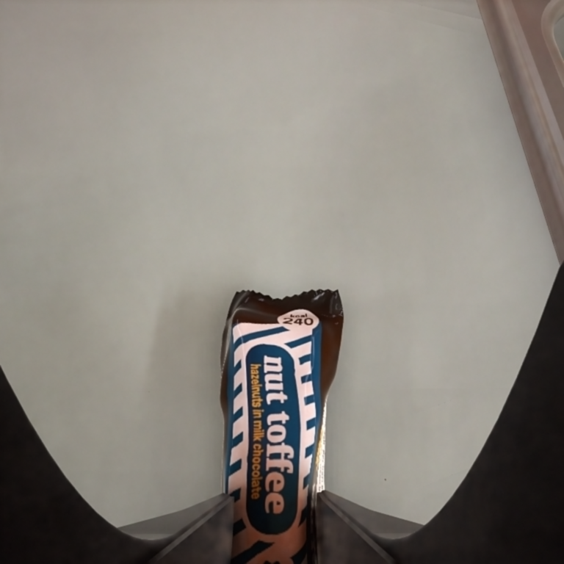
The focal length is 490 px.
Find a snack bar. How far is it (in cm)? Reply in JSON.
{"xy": [264, 356], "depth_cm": 12.8}
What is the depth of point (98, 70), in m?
0.253
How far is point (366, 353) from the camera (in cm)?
18.1
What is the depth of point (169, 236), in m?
0.204
